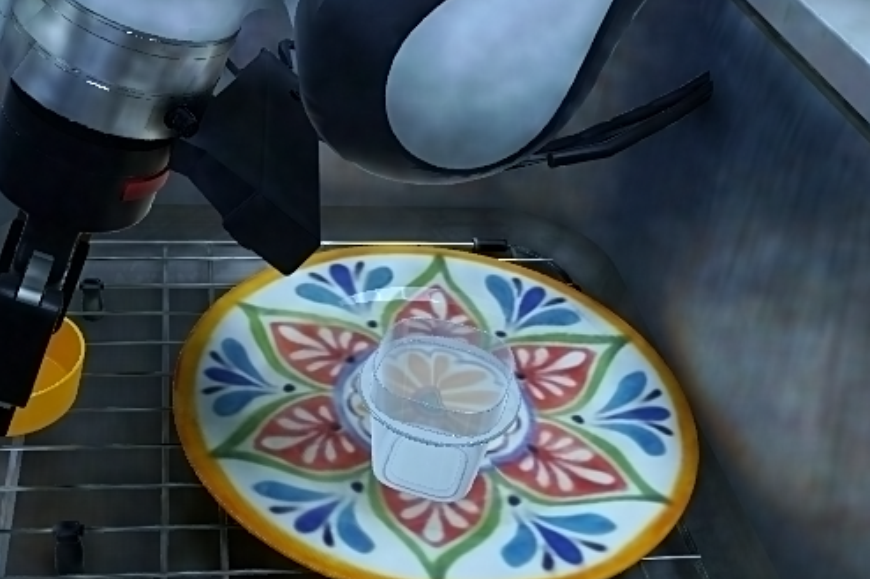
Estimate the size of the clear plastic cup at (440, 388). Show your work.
True span ~ 8.4 cm
Opposite edges: (406, 492), (462, 323)
Span in pixels = sqrt((462 - 406)**2 + (492 - 323)**2) = 178 px
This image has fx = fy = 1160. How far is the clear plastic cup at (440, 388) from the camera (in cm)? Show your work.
Distance from the camera = focal length * true span / span in pixels = 1160 * 8.4 / 178 = 54.7 cm
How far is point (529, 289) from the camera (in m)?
0.68
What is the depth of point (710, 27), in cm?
61.3
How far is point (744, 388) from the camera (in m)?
0.56
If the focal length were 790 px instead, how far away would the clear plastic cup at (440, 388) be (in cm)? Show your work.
Distance from the camera = focal length * true span / span in pixels = 790 * 8.4 / 178 = 37.3 cm
